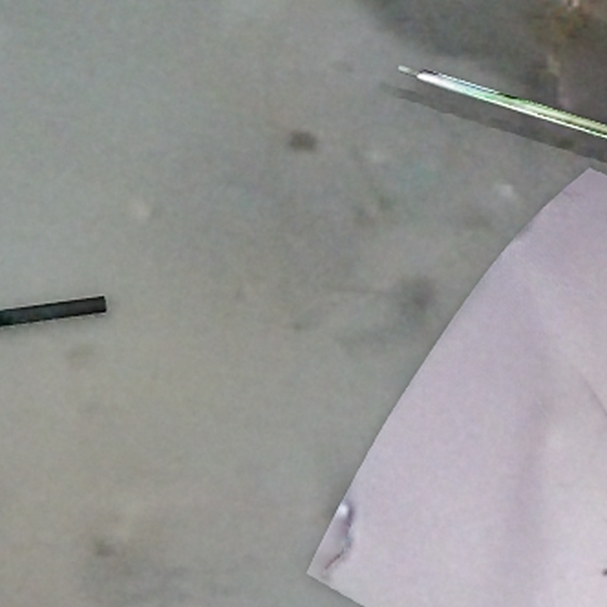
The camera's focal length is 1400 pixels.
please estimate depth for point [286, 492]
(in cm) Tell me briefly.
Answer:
In this image, the depth of point [286, 492] is roughly 70.2 centimetres.
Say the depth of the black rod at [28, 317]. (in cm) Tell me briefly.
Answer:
From the lens, the black rod at [28, 317] is about 76.2 centimetres away.
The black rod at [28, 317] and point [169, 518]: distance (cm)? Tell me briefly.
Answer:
The segment joining the black rod at [28, 317] and point [169, 518] has a length of 14.4 centimetres.
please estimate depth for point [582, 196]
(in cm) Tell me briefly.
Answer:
Point [582, 196] appears at a camera distance of 79.0 centimetres.
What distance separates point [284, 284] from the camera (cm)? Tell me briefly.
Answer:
Along the camera's viewing axis, point [284, 284] is 77.3 centimetres out.
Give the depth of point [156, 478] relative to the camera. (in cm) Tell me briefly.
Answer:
Point [156, 478] has a depth from the camera of 71.1 centimetres.
